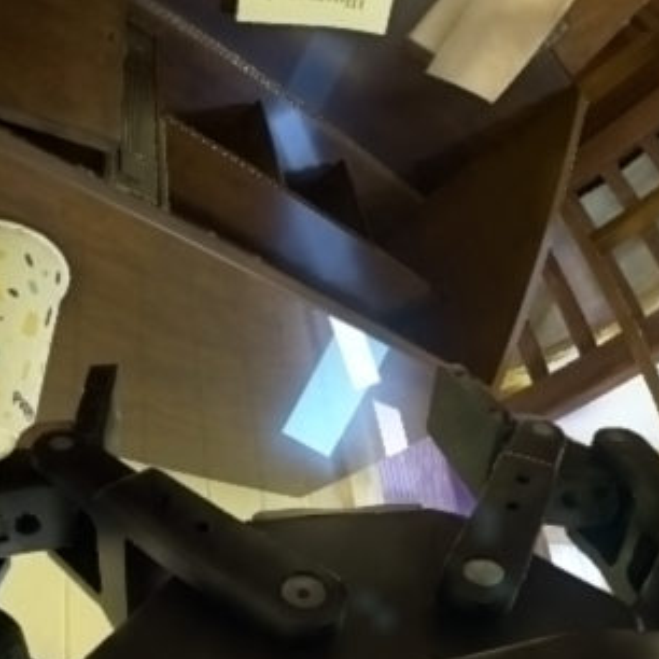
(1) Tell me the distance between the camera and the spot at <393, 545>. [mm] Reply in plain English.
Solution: Estimated at 93mm.
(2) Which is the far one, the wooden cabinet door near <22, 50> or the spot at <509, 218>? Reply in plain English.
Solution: Probably the spot at <509, 218>.
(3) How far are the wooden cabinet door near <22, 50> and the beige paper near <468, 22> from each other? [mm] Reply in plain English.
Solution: Estimated: 402mm.
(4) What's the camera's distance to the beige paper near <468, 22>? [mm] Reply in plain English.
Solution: It's roughly 515mm from the lens.
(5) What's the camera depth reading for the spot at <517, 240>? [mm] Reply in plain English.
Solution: Looks like 597mm.
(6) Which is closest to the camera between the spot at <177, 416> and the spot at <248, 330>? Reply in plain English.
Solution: I'd say the spot at <248, 330>.
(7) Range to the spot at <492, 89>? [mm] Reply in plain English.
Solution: Around 571mm.
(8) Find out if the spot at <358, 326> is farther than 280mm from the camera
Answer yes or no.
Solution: Yes.
